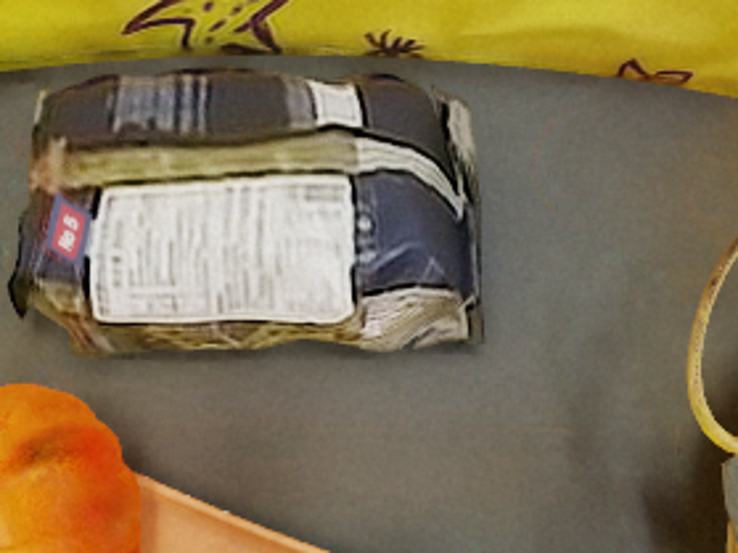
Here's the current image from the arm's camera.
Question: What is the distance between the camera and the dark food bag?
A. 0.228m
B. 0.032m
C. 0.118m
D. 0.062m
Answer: A.

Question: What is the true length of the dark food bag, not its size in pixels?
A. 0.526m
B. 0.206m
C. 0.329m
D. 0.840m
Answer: B.

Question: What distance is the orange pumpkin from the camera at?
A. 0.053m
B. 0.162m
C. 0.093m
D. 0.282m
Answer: B.

